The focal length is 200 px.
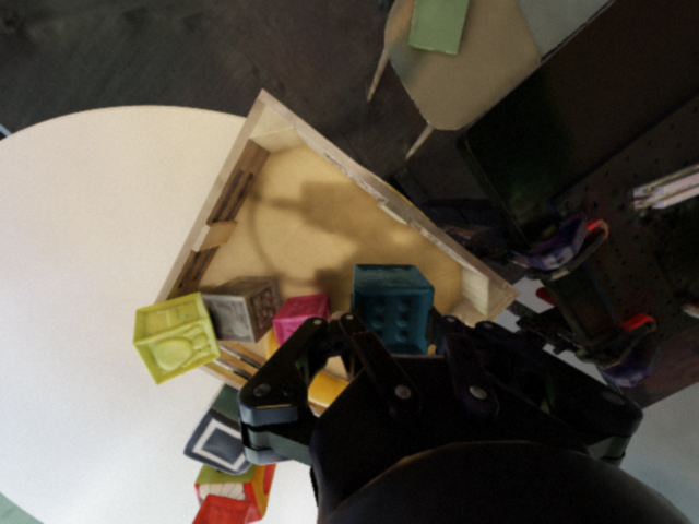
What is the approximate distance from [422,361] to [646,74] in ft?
1.374

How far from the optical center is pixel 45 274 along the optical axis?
26.2cm

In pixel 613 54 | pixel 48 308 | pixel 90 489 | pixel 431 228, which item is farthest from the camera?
pixel 90 489

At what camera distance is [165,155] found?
22.5 centimetres

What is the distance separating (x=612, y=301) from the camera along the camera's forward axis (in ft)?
0.968

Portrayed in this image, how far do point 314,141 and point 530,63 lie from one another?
104.2 centimetres

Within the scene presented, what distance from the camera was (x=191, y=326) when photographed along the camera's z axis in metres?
0.190

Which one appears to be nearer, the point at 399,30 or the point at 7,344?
the point at 7,344

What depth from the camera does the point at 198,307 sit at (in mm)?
210

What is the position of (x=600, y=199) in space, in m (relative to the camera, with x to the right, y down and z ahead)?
(0.312, -0.078, 0.256)

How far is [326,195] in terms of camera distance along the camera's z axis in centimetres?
23.0

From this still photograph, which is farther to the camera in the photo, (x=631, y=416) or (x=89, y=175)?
(x=89, y=175)

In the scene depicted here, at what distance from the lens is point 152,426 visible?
1.085ft

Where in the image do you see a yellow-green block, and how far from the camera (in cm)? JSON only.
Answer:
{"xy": [178, 337], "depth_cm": 18.5}

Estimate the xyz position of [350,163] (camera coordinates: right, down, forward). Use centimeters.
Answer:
(0.0, -8.5, 17.6)

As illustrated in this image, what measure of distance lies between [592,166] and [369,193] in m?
0.284

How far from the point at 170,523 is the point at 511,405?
692 millimetres

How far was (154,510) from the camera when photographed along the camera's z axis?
0.388m
